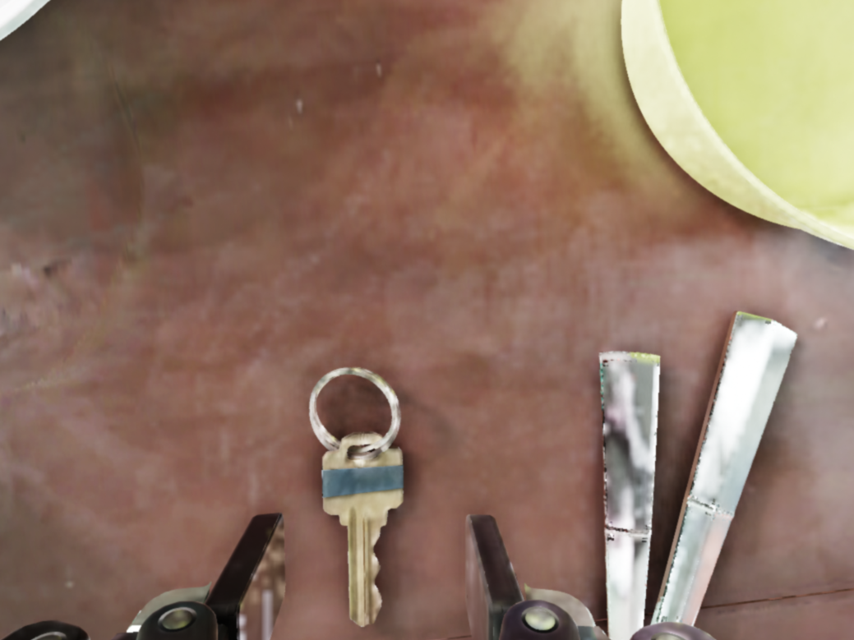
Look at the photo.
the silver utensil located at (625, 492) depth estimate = 146mm
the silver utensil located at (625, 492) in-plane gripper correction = right by 64mm, then up by 10mm
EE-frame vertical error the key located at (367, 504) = up by 6mm
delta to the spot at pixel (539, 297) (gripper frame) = right by 43mm, then up by 59mm, then forward by 15mm
